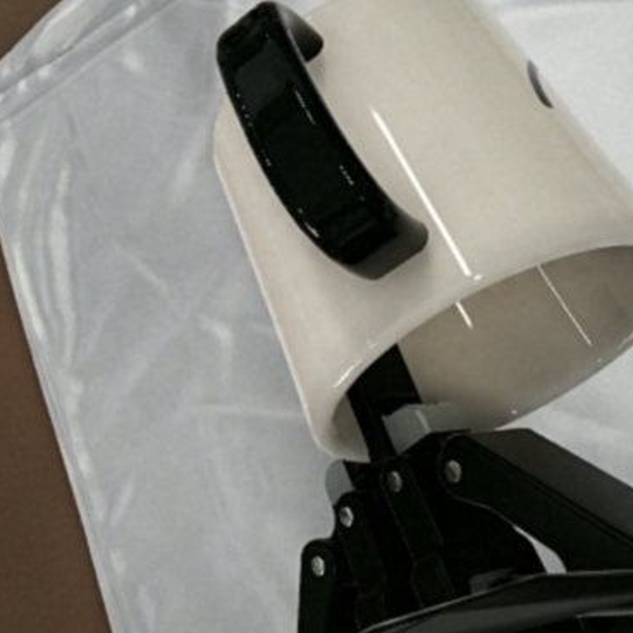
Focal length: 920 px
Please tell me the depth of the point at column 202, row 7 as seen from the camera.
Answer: about 621 mm
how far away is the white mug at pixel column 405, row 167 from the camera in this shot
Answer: about 191 mm
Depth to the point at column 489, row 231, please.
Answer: about 180 mm
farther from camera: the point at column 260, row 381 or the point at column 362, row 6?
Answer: the point at column 260, row 381
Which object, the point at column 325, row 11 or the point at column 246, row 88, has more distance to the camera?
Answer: the point at column 325, row 11
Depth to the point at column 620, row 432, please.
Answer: about 461 mm
